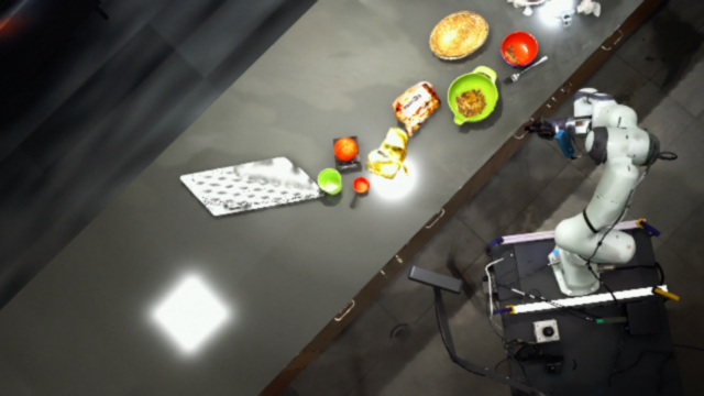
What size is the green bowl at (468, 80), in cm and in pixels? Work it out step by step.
Physical size ≈ 18.7 cm
Opposite edges: (449, 104), (495, 87)
Size in the image = √((495 - 449)² + (104 - 87)²) = 49 px
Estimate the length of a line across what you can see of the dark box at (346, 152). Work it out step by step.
Physical size ≈ 12.8 cm
Opposite edges: (345, 137), (349, 169)
Size in the image = √((349 - 345)² + (169 - 137)²) = 32 px
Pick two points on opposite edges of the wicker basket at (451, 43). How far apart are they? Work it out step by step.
Physical size ≈ 16.2 cm
Opposite edges: (448, 15), (467, 52)
Size in the image = √((467 - 448)² + (52 - 15)²) = 42 px
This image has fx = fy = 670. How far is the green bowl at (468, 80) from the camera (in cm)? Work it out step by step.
Depth = focal length · physical size / size in the image = 670 · 18.7 / 49 = 255.7 cm
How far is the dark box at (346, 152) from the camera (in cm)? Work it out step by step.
Depth = focal length · physical size / size in the image = 670 · 12.8 / 32 = 268.0 cm
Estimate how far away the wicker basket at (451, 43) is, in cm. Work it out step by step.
Depth = focal length · physical size / size in the image = 670 · 16.2 / 42 = 258.4 cm
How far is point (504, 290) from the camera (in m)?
2.56
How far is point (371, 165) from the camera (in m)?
2.59
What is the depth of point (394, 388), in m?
3.33
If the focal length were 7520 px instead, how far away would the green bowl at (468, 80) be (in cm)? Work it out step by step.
Depth = focal length · physical size / size in the image = 7520 · 18.7 / 49 = 2869.9 cm
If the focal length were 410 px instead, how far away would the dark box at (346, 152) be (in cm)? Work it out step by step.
Depth = focal length · physical size / size in the image = 410 · 12.8 / 32 = 164.0 cm
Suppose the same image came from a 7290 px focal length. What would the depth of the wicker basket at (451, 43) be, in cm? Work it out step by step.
Depth = focal length · physical size / size in the image = 7290 · 16.2 / 42 = 2811.9 cm
